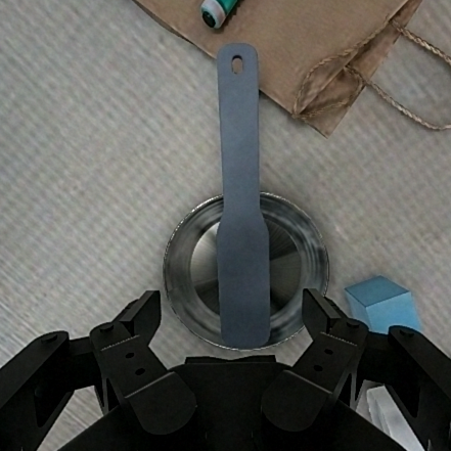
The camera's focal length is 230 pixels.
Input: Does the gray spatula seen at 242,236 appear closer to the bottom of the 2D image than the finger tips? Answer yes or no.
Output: no
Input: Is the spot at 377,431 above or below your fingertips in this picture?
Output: below
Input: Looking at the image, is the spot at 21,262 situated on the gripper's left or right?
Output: left
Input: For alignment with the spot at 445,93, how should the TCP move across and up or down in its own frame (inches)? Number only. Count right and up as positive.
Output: (+6.8, +5.8)
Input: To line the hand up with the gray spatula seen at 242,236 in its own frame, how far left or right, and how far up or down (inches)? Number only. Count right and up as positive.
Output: (+0.3, +1.4)
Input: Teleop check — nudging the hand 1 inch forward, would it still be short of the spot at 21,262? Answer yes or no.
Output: yes
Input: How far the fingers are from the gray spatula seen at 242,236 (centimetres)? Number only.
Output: 4.4
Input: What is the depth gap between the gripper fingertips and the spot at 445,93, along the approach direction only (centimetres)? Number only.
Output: 5.7
